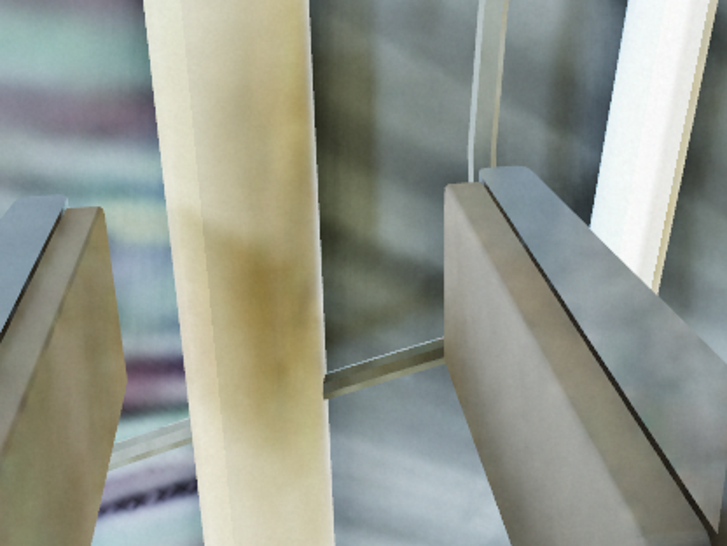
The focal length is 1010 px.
quick check: point (460, 520) or point (603, 4) closer to cam?
point (603, 4)
The white rod @ (670, 37) is less than 20 cm from camera, true? Yes or no?
yes
Compare point (488, 238) with point (542, 114): which one is closer to the camera?
point (488, 238)
Is point (128, 151) further back in the scene than point (481, 443)? Yes or no?
yes
How far away does the long tan tube @ (212, 97) sit from the point where this was shot (cm)?
around 8.7 cm
